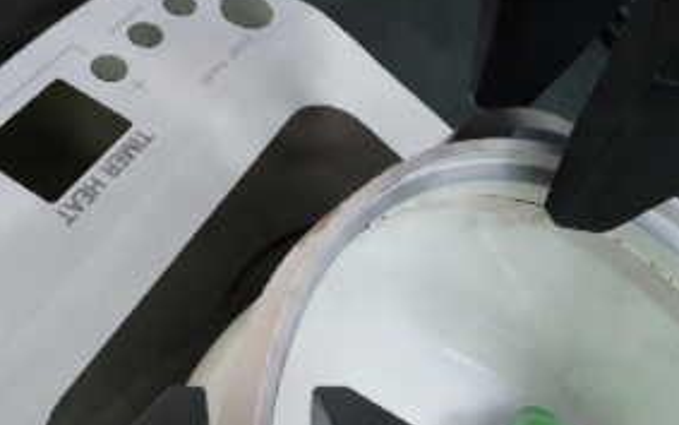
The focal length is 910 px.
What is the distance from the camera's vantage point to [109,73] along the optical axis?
19.2 cm

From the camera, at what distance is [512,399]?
20.0 centimetres

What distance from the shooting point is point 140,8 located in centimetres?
20.8

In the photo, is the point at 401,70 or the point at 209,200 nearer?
the point at 209,200

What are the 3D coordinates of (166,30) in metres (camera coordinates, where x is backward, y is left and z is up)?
(-0.206, 0.040, 0.042)

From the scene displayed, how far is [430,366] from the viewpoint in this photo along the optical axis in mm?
193

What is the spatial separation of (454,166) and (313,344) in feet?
0.177

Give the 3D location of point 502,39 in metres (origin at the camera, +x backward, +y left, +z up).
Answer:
(-0.169, -0.029, 0.032)

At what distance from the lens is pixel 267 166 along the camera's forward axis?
196 mm

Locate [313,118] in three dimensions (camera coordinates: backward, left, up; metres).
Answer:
(-0.209, 0.006, 0.022)

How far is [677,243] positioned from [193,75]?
10.1 cm

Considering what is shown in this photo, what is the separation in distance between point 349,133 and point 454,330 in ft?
0.164

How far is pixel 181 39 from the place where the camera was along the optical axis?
20.5cm

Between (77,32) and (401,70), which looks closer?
(77,32)

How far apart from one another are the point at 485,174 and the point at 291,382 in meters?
0.056

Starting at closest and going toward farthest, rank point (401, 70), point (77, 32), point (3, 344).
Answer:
point (3, 344) < point (77, 32) < point (401, 70)

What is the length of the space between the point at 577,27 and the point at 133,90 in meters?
0.090

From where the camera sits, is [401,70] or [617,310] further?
[401,70]

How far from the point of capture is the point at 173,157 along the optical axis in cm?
18.4

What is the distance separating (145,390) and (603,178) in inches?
3.26

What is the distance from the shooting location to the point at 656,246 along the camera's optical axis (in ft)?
0.543

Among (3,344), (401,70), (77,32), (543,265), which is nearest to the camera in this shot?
(3,344)

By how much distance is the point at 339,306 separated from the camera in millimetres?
183
